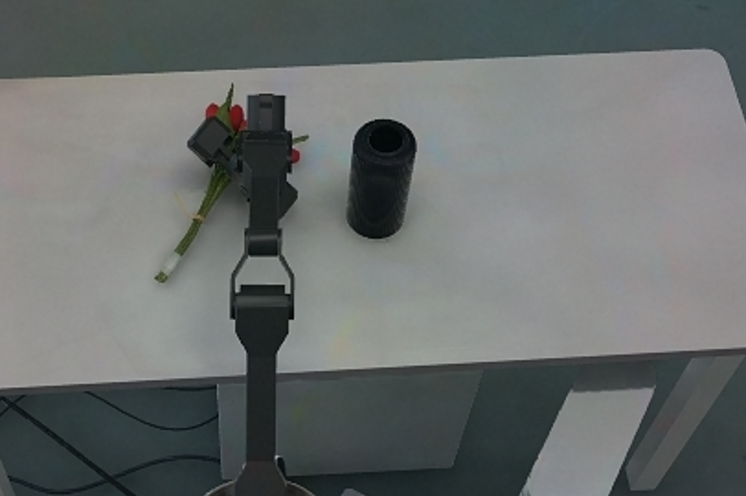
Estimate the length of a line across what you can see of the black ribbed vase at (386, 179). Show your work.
Actual size ≈ 9.3 cm
Edge pixels: (349, 175), (411, 182)
Size in the image = √((411 − 349)² + (182 − 175)²) = 62 px
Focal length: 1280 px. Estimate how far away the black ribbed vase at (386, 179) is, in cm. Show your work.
Depth = focal length × actual size ÷ size in the image = 1280 × 9.3 ÷ 62 = 192.0 cm
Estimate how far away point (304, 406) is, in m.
2.333
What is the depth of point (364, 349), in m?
1.919
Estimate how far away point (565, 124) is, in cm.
215.5
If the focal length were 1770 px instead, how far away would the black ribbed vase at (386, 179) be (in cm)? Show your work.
Depth = focal length × actual size ÷ size in the image = 1770 × 9.3 ÷ 62 = 265.5 cm
